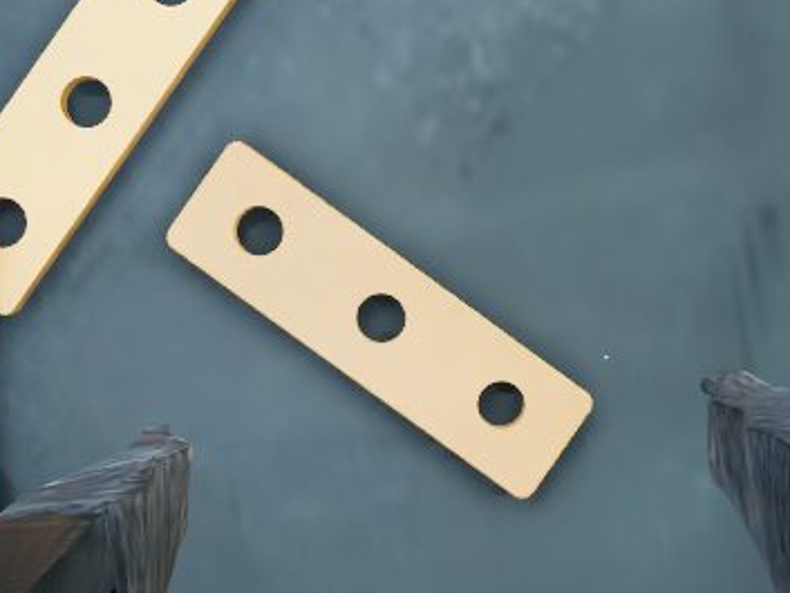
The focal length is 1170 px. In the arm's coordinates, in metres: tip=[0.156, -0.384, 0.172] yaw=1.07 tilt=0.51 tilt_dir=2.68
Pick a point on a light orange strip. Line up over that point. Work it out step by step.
Light orange strip: at (435, 354)
Going straight down, the gripper lands at: (433, 350)
Offset right in the picture ~ 0.000 m
Offset up in the picture ~ -0.001 m
Picture right, in the arm's axes = (cos(yaw), sin(yaw)) = (cos(1.07), sin(1.07)) = (0.480, 0.877)
Picture up, in the arm's axes = (-sin(yaw), cos(yaw)) = (-0.877, 0.480)
Move = offset right * picture right + offset up * picture up = 0.000 * (0.480, 0.877) + (-0.001) * (-0.877, 0.480) = (0.001, 0.000) m
New position = tip + move = (0.156, -0.384) + (0.001, 0.000) = (0.157, -0.384) m
Length of the move = sqrt(0.001**2 + 0.000**2) = 0.001 m
Already lined up (within 0.02 m)? 0.001 < 0.02, so yes
